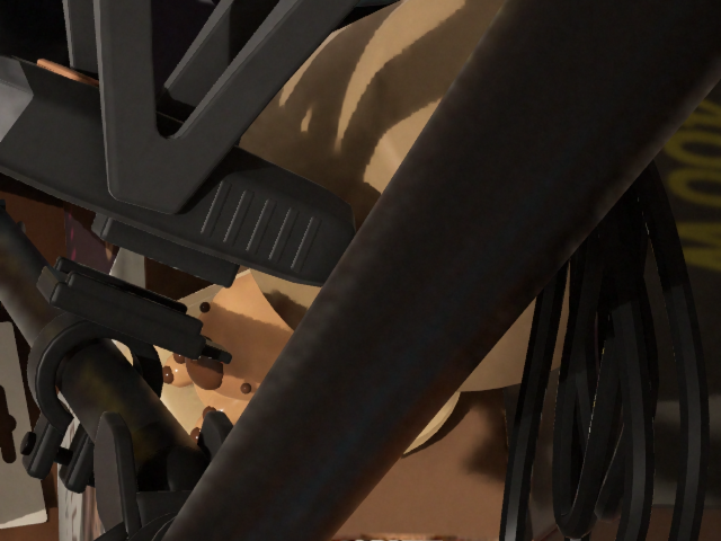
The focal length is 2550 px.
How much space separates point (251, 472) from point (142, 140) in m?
0.168

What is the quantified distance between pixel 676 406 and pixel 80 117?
25.0cm

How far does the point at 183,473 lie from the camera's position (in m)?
0.440

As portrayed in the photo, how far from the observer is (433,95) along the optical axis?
0.558m

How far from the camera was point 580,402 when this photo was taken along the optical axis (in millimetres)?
323

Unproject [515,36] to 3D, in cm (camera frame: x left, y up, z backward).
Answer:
(-1.5, 2.2, -23.9)

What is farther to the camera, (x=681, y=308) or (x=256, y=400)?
(x=256, y=400)

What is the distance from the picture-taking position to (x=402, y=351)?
0.294m

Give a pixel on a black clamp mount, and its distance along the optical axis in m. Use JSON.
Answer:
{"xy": [99, 313], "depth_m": 0.523}

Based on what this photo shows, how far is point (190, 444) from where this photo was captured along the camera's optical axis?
1.476 feet

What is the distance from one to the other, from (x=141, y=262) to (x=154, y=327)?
199 mm

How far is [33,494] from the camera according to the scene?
34.41 inches

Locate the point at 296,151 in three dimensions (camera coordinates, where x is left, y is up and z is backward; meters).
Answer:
(0.014, 0.027, -0.578)

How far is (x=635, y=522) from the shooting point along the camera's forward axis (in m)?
0.290

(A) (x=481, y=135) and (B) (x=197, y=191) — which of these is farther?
(B) (x=197, y=191)

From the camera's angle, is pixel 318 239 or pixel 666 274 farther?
pixel 318 239

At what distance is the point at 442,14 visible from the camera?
0.566m

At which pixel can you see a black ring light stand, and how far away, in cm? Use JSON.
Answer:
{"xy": [425, 274], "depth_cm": 27.7}
